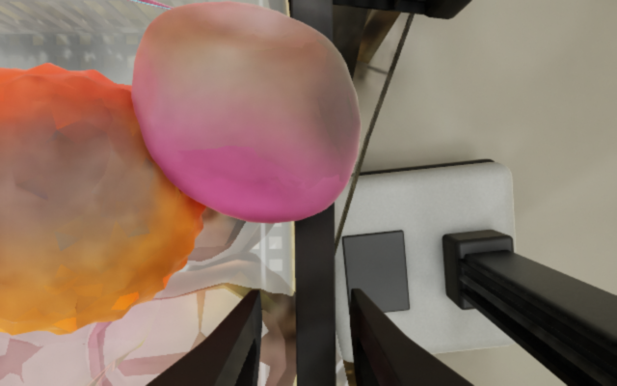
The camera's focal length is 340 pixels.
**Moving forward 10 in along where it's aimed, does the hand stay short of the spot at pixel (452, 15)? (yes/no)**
no

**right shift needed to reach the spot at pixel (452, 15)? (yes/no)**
yes

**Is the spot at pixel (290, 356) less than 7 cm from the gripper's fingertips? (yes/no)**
yes

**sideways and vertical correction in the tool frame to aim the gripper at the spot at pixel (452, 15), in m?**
right: 0.105 m, up: 0.092 m

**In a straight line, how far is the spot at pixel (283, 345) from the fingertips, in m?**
approx. 0.028 m

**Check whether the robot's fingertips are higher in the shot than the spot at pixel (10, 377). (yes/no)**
yes

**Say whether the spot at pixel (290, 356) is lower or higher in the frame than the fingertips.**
lower

